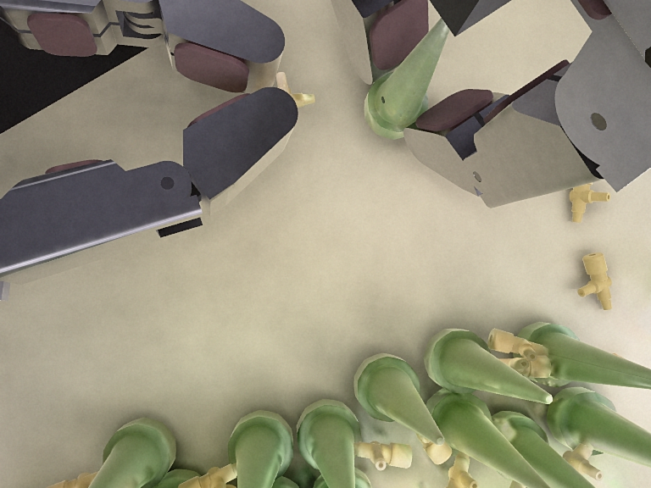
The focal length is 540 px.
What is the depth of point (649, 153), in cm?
12.3
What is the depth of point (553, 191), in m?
0.17
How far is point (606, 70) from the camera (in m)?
0.12
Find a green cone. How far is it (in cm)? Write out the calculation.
Pixel: (448, 347)
Edges: (423, 357), (550, 372)
Size in the image = sqrt((550 - 423)**2 + (372 - 357)**2) = 128 px
Real size ~ 5.7 cm
Distance = focal length * real size / size in the image = 540 * 5.7 / 128 = 24.0 cm
